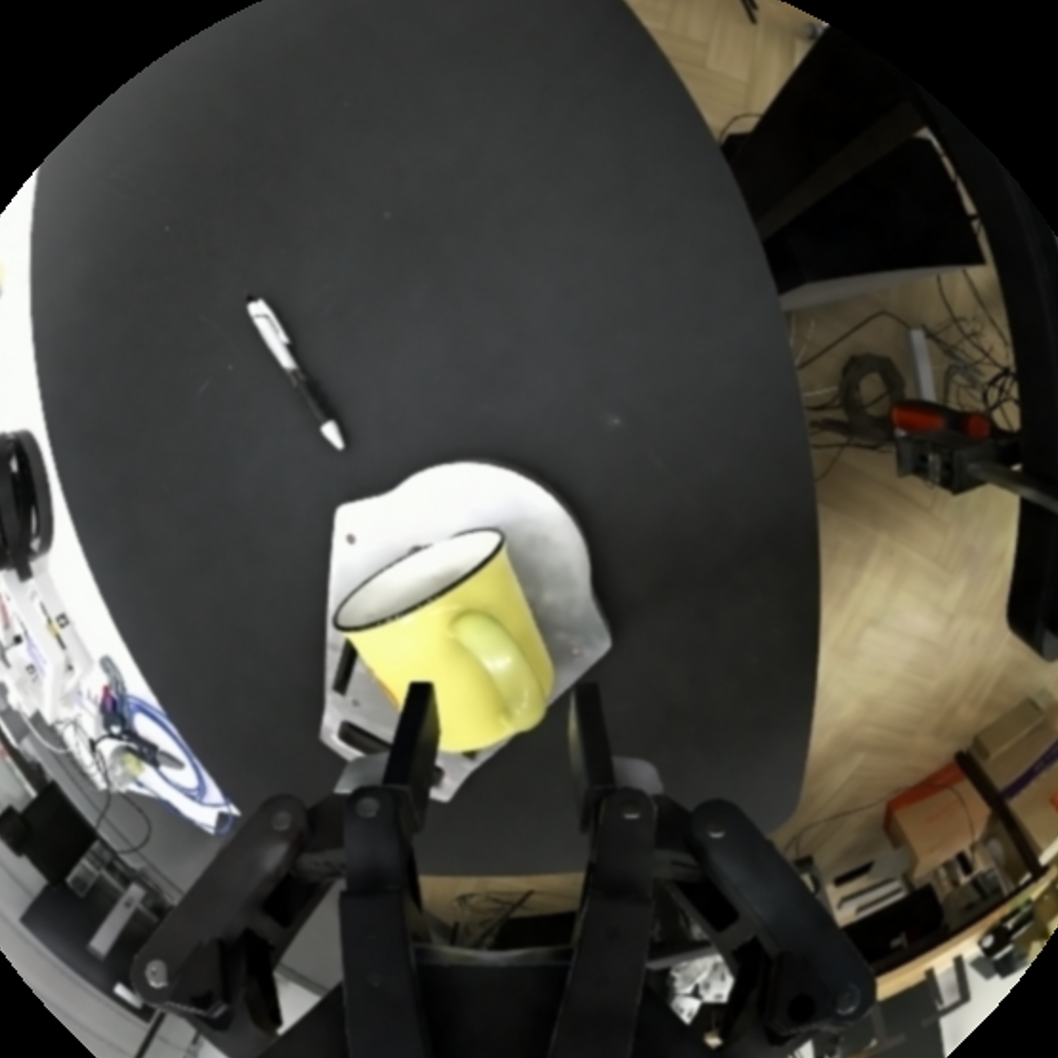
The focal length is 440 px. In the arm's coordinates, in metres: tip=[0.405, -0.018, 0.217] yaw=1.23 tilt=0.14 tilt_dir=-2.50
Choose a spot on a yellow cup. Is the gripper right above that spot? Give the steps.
Yellow cup: pixel (486, 690)
Spot straight below the gripper: (540, 554)
Gap right in the image ≈ -0.017 m
Gap up in the image ≈ -0.037 m
Image right, in the arm's axes = (cos(yaw), sin(yaw)) = (cos(1.23), sin(1.23)) = (0.334, 0.942)
Image up, in the arm's axes = (-sin(yaw), cos(yaw)) = (-0.942, 0.334)
Move = gap right · image right + gap up · image up = -0.017 · (0.334, 0.942) + (-0.037) · (-0.942, 0.334) = (0.029, -0.028) m
New position = tip + move = (0.405, -0.018) + (0.029, -0.028) = (0.434, -0.046) m
Distance to move = √(0.029² + (-0.028)²) = 0.040 m
Lined up (within 0.02 m)? 0.040 ≥ 0.02, so no
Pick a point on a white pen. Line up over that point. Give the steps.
White pen: pixel (254, 308)
Spot straight below the gripper: (540, 554)
Gap right in the image ≈ -0.189 m
Gap up in the image ≈ 0.166 m
Image right, in the arm's axes = (cos(yaw), sin(yaw)) = (cos(1.23), sin(1.23)) = (0.334, 0.942)
Image up, in the arm's axes = (-sin(yaw), cos(yaw)) = (-0.942, 0.334)
Move = gap right · image right + gap up · image up = -0.189 · (0.334, 0.942) + 0.166 · (-0.942, 0.334) = (-0.219, -0.123) m
New position = tip + move = (0.405, -0.018) + (-0.219, -0.123) = (0.186, -0.141) m
Distance to move = √((-0.219)² + (-0.123)²) = 0.251 m
Already lined up (within 0.02 m)? 0.251 ≥ 0.02, so no
